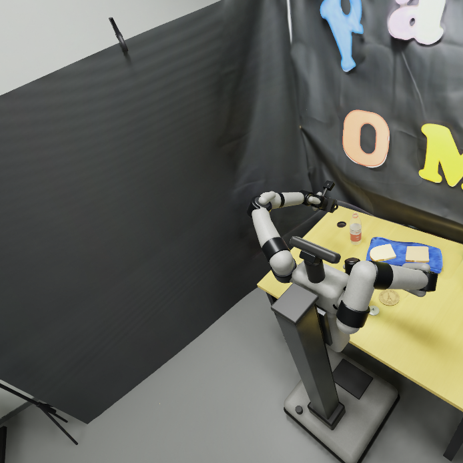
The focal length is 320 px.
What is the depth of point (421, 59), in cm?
124.8
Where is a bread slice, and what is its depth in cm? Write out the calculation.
Pixel: (389, 254)
Endpoints: (370, 256), (393, 250)
Size in the image = sqrt((393 - 370)^2 + (256 - 250)^2) = 24 px
Physical size ≈ 12.2 cm
Depth = focal length * physical size / size in the image = 320 * 12.2 / 24 = 162.7 cm
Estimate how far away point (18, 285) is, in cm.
158.3
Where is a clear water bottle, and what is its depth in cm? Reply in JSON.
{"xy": [353, 226], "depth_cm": 172.8}
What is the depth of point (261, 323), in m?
2.502
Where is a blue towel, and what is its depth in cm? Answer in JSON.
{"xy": [436, 261], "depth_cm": 157.8}
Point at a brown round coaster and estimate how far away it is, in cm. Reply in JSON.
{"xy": [386, 299], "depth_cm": 153.5}
